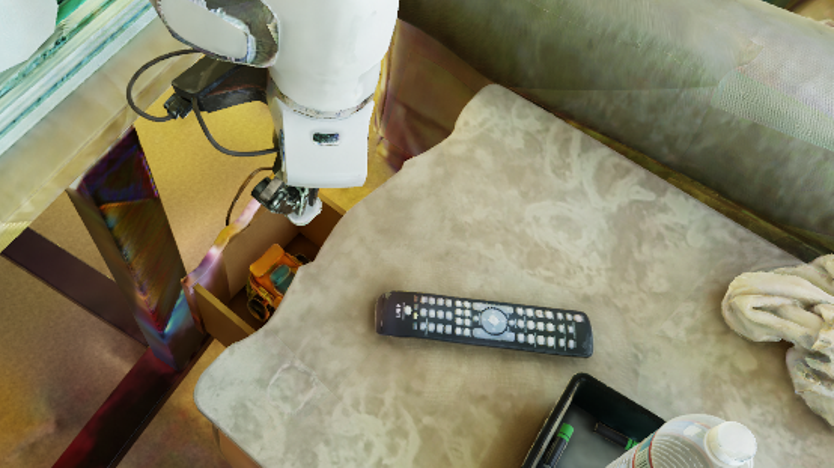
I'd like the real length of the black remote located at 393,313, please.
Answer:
21.3cm
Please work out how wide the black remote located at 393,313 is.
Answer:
4.7cm
